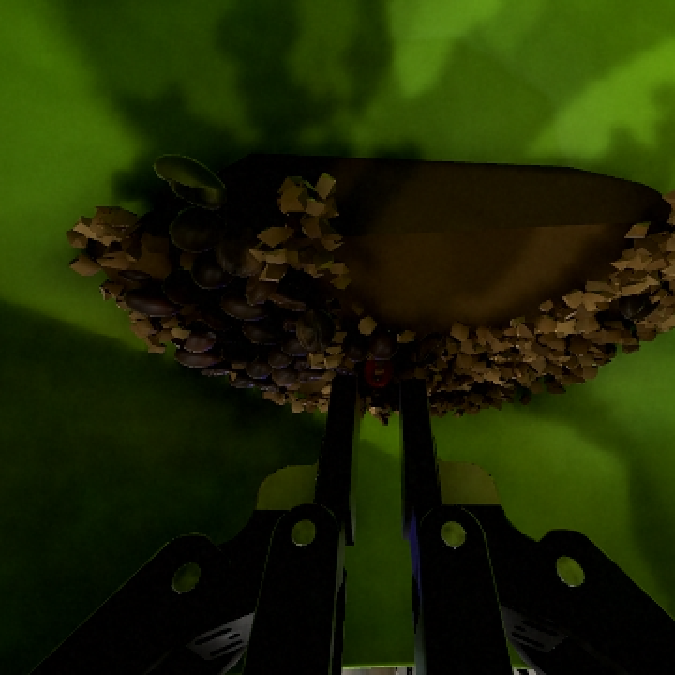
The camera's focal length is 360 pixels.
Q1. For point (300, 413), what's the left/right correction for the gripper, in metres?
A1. 0.026 to the left

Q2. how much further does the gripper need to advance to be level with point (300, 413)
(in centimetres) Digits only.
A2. 0.5

